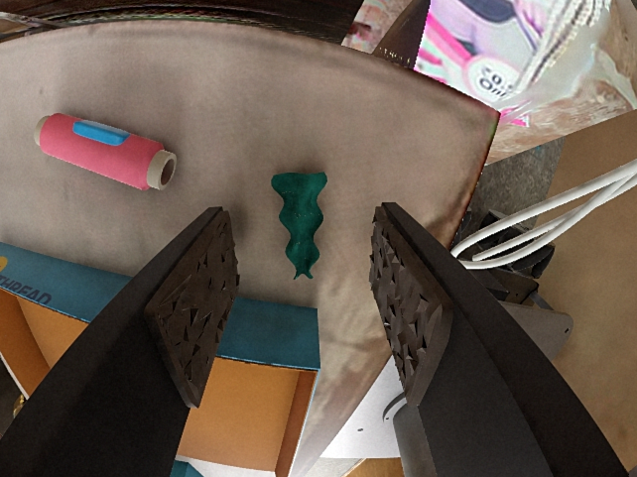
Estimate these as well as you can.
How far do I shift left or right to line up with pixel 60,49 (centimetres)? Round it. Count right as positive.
-10
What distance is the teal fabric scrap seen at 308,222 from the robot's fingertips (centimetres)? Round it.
2
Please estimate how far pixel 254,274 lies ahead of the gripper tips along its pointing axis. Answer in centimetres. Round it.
2
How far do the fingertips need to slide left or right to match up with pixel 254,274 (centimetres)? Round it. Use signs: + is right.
-2
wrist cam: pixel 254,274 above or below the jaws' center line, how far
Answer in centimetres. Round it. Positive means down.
+2
